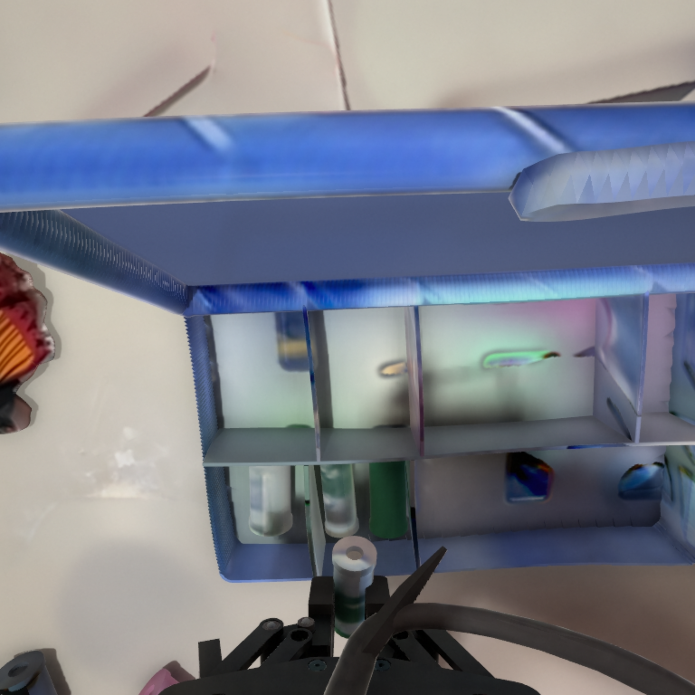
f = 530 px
**Estimate how far from the lens the thread spool at (274,490) is.**
Around 0.217m.

**The surface at (595,374) vs the surface at (403,128), which is nearer the lens?**
It looks like the surface at (403,128) is nearer.

**So how far away from us is the surface at (424,671) in this picture?**
0.129m.

